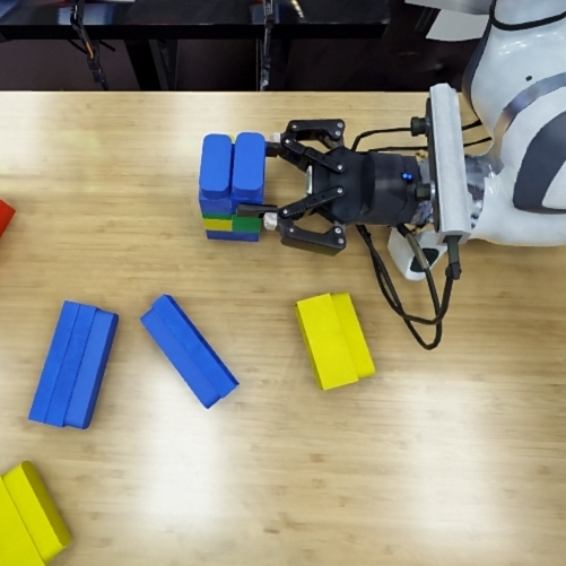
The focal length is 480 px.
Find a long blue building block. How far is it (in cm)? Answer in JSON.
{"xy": [208, 375], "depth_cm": 50.1}
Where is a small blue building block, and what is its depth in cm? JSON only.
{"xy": [244, 188], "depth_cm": 43.3}
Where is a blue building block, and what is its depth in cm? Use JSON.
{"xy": [219, 150], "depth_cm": 45.2}
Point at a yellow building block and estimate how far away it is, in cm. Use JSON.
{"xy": [5, 508], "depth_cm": 46.7}
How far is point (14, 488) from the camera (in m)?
0.474
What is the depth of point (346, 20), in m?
0.661
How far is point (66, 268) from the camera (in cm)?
57.9
